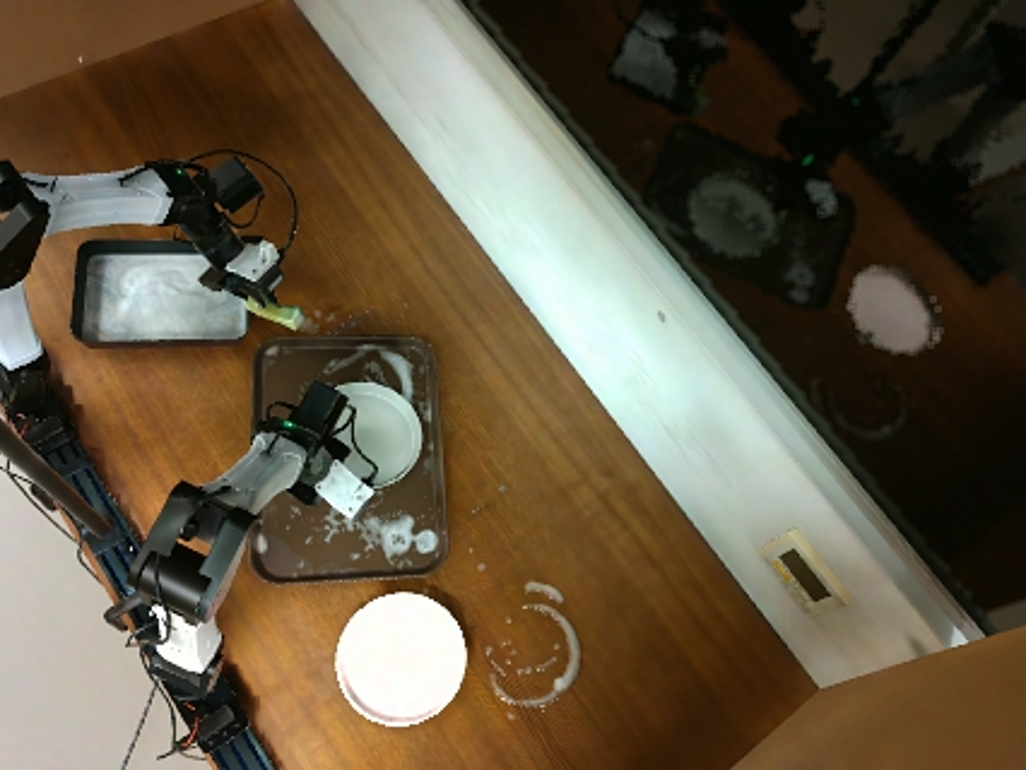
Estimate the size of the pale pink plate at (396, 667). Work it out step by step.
Actual size ≈ 18.3 cm
Edge pixels: (401, 594), (401, 724)
Apparent size = 724 - 594 = 130 px
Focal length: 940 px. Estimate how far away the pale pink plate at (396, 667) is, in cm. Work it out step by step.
Depth = focal length · actual size / apparent size = 940 · 18.3 / 130 = 132.3 cm
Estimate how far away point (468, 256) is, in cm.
168.7
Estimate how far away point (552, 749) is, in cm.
138.6
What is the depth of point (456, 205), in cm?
170.1
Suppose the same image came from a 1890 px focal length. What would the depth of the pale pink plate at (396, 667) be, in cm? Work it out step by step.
Depth = focal length · actual size / apparent size = 1890 · 18.3 / 130 = 266.1 cm
